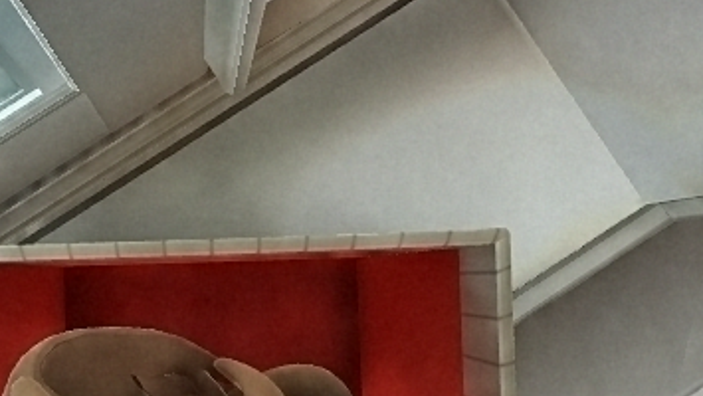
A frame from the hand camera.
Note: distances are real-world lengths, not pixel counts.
Input: Can you measure the spot at 561,385 to the spot at 181,88?
Output: About 219 millimetres.
Input: Determine whether the spot at 6,353 is located at a distance greater than 200 millimetres from the camera.
Output: Nope.
Input: how far is it the spot at 6,353 to the spot at 274,92
Output: About 94 millimetres.
Input: How far does the camera sit from the spot at 426,373?
Output: About 130 millimetres.
Input: How far does the spot at 244,290 lie from the point of view of this shot?
Output: About 178 millimetres.
Input: From the camera's point of view, is the spot at 76,301 more than 320 millimetres away?
Output: Nope.
Input: Of the spot at 274,92 and the spot at 561,385, which has the smaller depth?
Output: The spot at 274,92.
Input: What's the depth to the spot at 181,88?
Output: About 171 millimetres.
